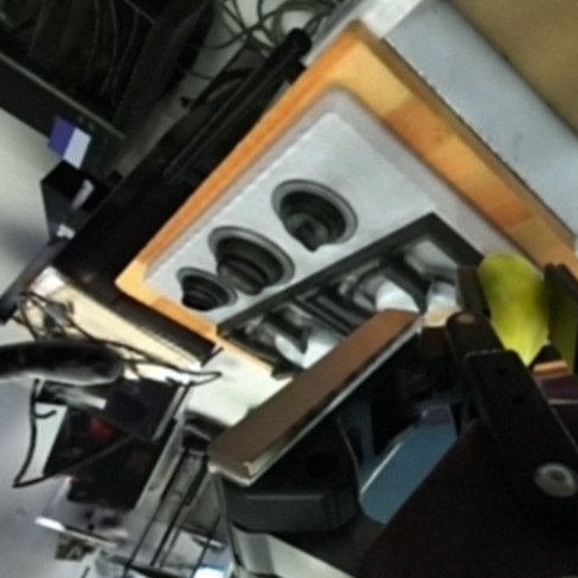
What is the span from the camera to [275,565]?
0.284 ft

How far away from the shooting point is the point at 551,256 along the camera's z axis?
24.0cm

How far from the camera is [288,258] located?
322mm

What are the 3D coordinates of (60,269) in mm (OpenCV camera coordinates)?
(-255, -30, 665)

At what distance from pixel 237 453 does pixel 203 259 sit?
29.8cm

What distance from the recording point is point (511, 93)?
237 millimetres

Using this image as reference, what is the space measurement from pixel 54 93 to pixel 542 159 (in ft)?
3.519

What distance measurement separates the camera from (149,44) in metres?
0.851

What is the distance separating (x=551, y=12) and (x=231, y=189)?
20.3cm

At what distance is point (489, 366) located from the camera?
0.300ft

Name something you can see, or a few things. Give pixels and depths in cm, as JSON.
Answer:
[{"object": "stove knob", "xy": [311, 216], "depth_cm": 25.5}]

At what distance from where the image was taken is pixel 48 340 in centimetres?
87.0

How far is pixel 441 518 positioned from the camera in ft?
0.235

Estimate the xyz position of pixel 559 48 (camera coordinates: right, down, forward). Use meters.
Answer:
(0.148, -0.133, 0.229)
